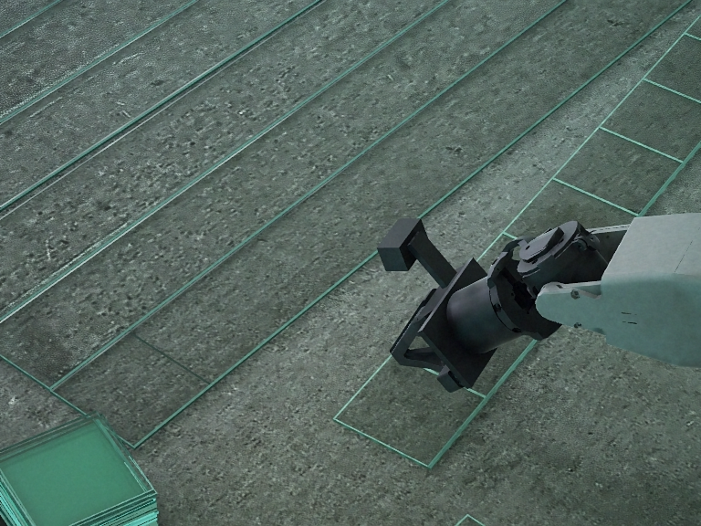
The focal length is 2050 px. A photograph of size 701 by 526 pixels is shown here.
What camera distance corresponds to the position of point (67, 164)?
79.49 inches

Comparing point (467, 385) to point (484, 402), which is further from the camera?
point (484, 402)

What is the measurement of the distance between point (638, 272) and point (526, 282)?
0.343 feet

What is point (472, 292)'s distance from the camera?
1691mm

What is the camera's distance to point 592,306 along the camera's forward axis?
1590 millimetres

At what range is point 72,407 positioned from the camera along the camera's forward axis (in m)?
1.784

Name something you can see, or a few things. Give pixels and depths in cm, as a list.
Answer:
- stacked glass squares (60,470): 165.1 cm
- long clear glass strip (318,256): 193.9 cm

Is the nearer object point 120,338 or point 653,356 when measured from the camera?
point 653,356

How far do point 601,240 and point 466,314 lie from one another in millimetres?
128

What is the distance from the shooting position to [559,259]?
160.3 cm

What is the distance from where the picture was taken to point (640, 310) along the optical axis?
5.160 ft

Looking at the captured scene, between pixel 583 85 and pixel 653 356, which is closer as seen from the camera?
pixel 653 356

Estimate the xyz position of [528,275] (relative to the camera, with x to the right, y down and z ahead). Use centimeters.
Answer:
(14.1, 1.0, 161.7)

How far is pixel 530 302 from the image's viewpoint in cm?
169.1

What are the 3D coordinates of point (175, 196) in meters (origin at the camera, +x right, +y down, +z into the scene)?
(-0.170, -0.064, 1.992)

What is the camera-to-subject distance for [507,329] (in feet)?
5.488

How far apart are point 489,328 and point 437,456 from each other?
14.4cm

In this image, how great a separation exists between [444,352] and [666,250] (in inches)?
8.68
